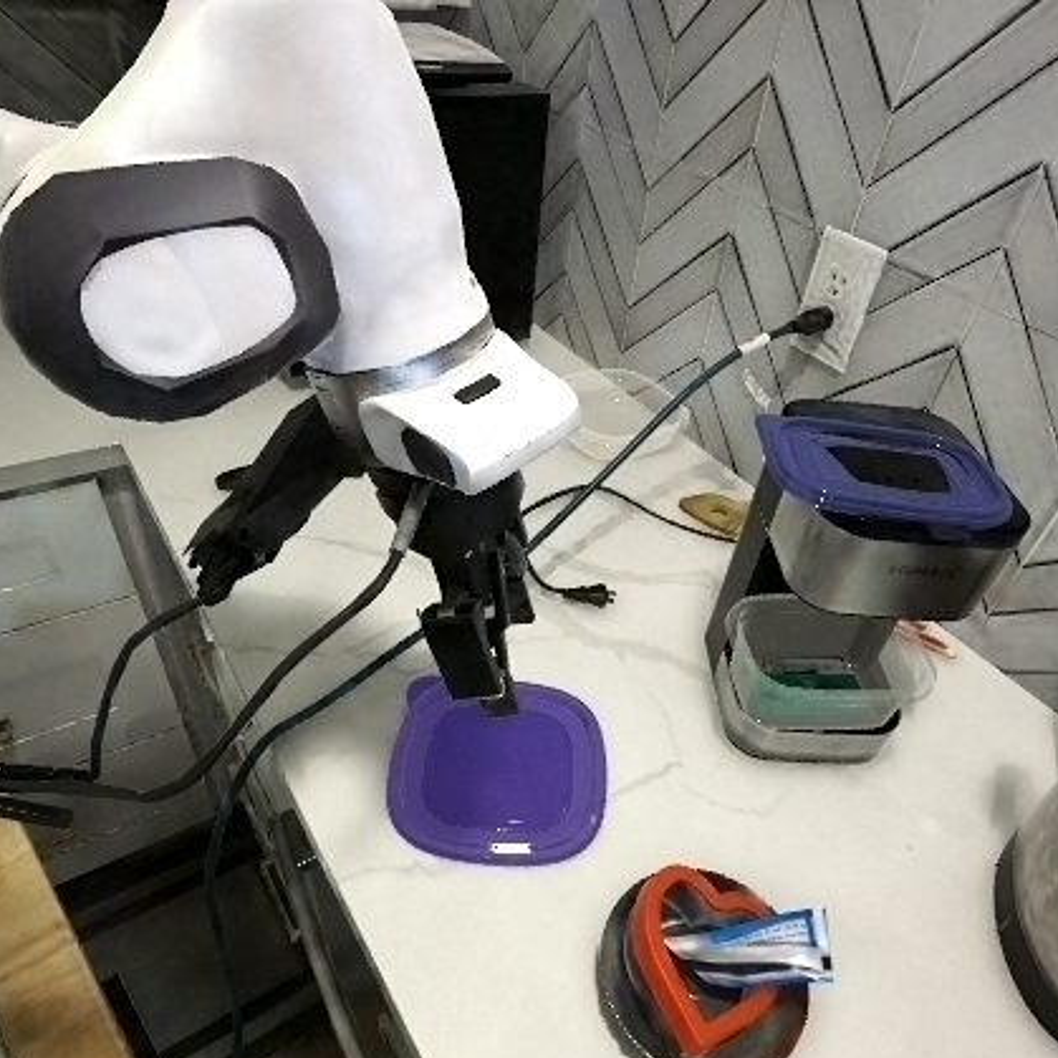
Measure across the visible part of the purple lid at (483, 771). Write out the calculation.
Physical span ≈ 16.9 cm
Edges: (389, 764), (605, 781)
Span in the image = √((605 − 389)² + (781 − 764)²) = 217 px
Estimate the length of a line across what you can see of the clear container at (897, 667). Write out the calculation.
Physical span ≈ 15.5 cm
Edges: (729, 661), (934, 661)
Span in the image = 934 − 729 = 205 px
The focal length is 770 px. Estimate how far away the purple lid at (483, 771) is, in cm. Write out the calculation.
Depth = focal length × physical span / span in the image = 770 × 16.9 / 217 = 60.0 cm
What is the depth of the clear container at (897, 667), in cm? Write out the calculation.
Depth = focal length × physical span / span in the image = 770 × 15.5 / 205 = 58.2 cm
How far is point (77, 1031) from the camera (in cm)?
62.4
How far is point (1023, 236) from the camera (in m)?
0.63
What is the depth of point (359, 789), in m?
0.59
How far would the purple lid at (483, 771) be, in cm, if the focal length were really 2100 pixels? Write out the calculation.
Depth = focal length × physical span / span in the image = 2100 × 16.9 / 217 = 163.5 cm
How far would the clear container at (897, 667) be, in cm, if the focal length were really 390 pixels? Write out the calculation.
Depth = focal length × physical span / span in the image = 390 × 15.5 / 205 = 29.5 cm
